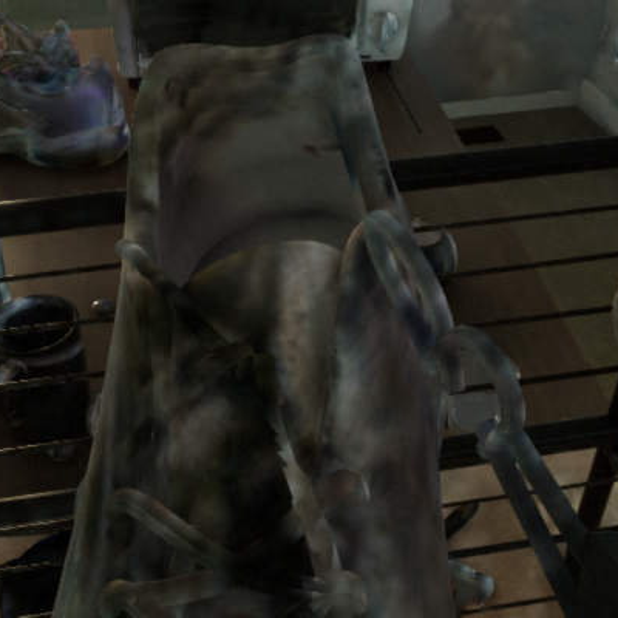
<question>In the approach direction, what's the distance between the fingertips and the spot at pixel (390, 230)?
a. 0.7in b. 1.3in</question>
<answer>b. 1.3in</answer>
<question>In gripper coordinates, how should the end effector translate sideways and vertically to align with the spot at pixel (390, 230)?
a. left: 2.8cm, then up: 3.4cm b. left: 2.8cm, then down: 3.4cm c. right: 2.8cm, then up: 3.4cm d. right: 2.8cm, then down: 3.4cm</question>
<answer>c. right: 2.8cm, then up: 3.4cm</answer>
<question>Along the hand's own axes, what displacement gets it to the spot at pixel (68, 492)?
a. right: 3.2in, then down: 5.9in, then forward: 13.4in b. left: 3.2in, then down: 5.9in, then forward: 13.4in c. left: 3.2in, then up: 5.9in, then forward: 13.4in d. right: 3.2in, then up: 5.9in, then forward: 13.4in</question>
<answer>b. left: 3.2in, then down: 5.9in, then forward: 13.4in</answer>
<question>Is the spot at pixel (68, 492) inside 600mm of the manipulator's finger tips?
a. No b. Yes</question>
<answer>b. Yes</answer>
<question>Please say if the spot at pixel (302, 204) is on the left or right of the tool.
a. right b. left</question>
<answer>a. right</answer>
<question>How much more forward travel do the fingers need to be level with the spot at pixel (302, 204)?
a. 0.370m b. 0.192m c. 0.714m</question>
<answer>b. 0.192m</answer>
